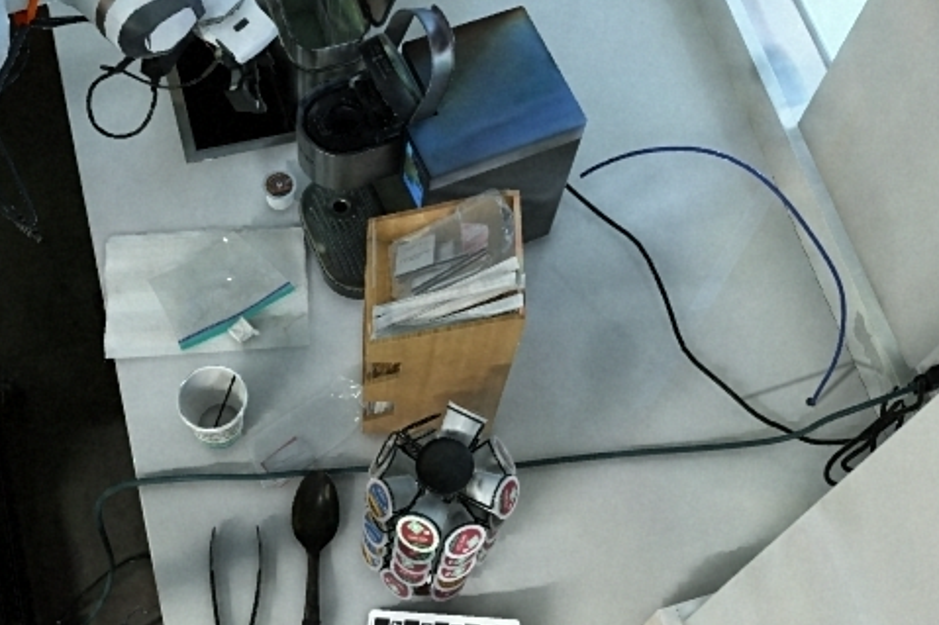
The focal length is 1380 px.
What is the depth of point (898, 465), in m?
1.07
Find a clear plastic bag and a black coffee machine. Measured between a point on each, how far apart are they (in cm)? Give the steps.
Clear plastic bag: pixel (296, 453), depth ≈ 185.8 cm
Black coffee machine: pixel (449, 100), depth ≈ 178.0 cm
Offset in the image plane ≈ 51.7 cm
Depth offset = 185.8 - 178.0 = 7.8 cm
Straight-line distance = √(offset in the image plane² + depth offset²) = √(51.7² + 7.8²) = 52.3 cm
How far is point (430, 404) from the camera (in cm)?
179.4
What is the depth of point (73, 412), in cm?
274.4
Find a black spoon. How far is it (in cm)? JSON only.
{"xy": [310, 500], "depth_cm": 182.5}
